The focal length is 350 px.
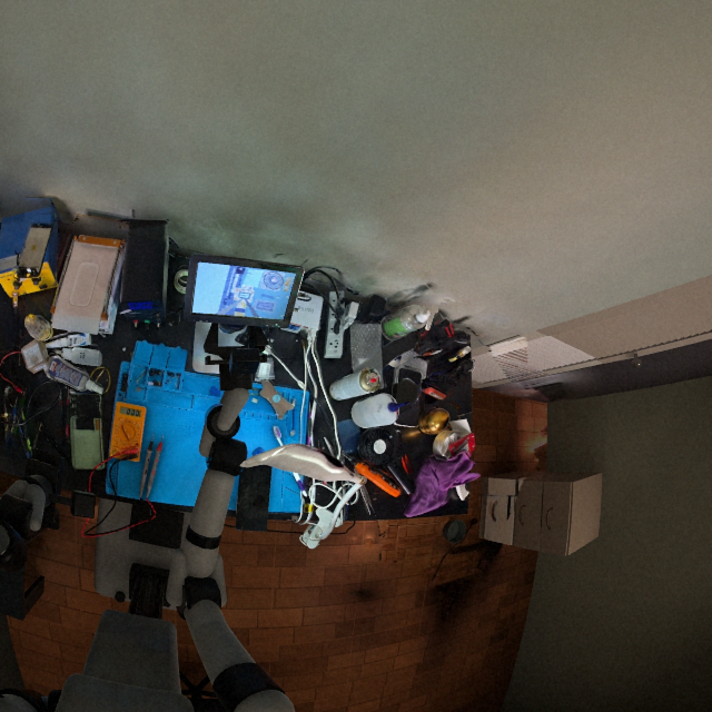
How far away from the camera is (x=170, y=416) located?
2.223 ft

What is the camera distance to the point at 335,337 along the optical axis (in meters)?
0.875

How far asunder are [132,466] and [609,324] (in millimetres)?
1435

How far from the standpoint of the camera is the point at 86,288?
0.558 meters

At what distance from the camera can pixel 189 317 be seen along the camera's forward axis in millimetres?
504

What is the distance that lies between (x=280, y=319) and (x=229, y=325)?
0.087 metres

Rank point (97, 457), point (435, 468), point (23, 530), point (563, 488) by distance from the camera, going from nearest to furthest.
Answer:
point (23, 530) < point (97, 457) < point (435, 468) < point (563, 488)

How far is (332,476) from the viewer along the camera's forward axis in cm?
51.1

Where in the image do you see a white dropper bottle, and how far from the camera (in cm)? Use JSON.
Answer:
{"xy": [95, 355], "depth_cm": 59.2}

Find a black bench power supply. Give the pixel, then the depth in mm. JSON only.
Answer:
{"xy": [151, 295], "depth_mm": 574}

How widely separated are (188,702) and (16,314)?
2.675 feet

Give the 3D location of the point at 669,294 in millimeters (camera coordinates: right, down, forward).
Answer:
(885, -175, 697)

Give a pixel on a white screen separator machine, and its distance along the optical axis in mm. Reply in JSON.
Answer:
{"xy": [96, 308], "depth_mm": 564}

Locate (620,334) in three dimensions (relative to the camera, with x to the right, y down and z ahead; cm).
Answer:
(98.2, -8.1, 104.0)

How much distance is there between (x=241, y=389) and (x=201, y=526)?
25.0cm

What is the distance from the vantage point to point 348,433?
866mm

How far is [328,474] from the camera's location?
504 mm

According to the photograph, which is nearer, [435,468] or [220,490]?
[220,490]

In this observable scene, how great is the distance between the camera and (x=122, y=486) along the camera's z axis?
594 mm

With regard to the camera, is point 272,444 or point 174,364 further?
point 272,444
